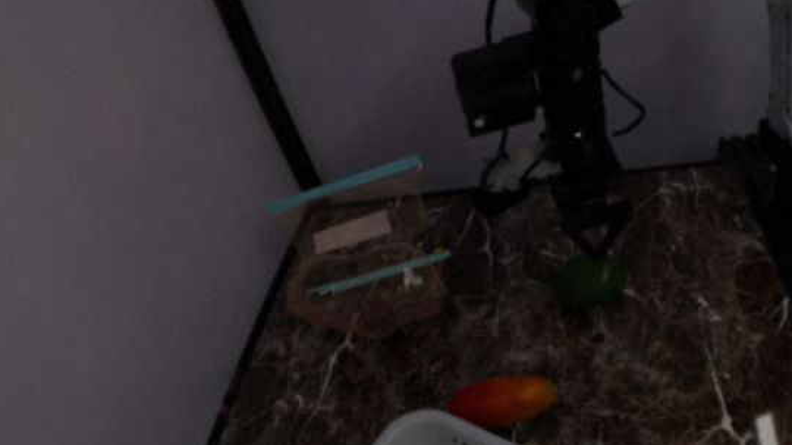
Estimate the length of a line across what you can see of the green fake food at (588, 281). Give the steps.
True size: about 7.6 cm
Edges: (568, 302), (615, 255)
Apparent size = sqrt((615 - 568)^2 + (302 - 255)^2) = 66 px
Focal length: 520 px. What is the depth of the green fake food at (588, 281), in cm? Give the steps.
Distance = focal length * true size / apparent size = 520 * 7.6 / 66 = 59.9 cm
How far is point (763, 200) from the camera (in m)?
0.628
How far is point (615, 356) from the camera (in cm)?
54.6
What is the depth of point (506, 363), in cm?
57.4
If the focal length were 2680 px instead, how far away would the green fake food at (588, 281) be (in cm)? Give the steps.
Distance = focal length * true size / apparent size = 2680 * 7.6 / 66 = 308.6 cm
